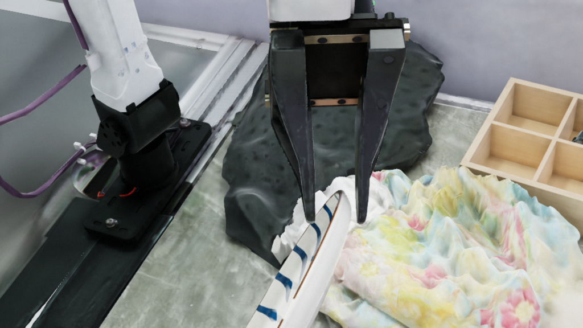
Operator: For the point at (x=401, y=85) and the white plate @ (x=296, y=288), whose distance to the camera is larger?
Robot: The point at (x=401, y=85)
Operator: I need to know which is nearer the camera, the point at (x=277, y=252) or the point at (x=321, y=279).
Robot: The point at (x=321, y=279)
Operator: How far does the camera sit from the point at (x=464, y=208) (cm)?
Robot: 88.5 centimeters
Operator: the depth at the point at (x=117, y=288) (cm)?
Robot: 90.4 centimeters
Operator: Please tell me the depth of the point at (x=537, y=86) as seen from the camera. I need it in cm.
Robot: 97.8 centimeters
